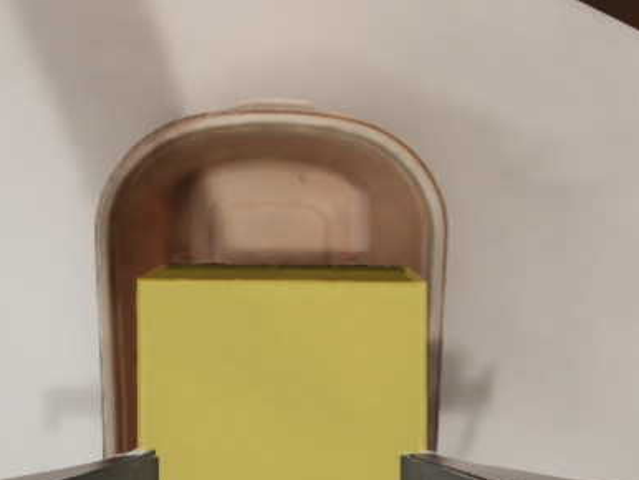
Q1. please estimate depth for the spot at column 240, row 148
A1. 203 mm.

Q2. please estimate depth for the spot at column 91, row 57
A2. 211 mm.

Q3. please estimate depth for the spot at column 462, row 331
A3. 249 mm.

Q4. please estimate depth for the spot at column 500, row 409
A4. 257 mm.

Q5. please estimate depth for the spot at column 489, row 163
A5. 235 mm.

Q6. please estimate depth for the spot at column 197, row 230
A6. 227 mm.

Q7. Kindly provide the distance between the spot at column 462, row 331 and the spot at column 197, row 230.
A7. 120 mm.

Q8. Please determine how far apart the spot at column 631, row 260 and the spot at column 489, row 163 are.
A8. 76 mm.

